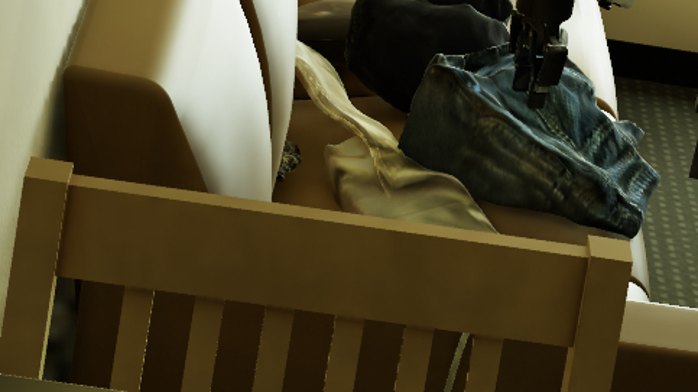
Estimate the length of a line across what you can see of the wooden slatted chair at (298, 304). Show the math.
Physical span ≈ 45.9 cm
Edge pixels: (11, 264), (616, 350)
Span in the image = √((616 − 11)² + (350 − 264)²) = 611 px
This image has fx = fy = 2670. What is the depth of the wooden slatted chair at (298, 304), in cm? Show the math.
Depth = focal length × physical span ÷ span in the image = 2670 × 45.9 ÷ 611 = 200.6 cm
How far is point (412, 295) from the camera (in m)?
2.02
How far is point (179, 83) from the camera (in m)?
2.78
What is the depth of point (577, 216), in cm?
351.6
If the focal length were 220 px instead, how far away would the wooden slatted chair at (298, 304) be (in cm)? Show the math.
Depth = focal length × physical span ÷ span in the image = 220 × 45.9 ÷ 611 = 16.5 cm
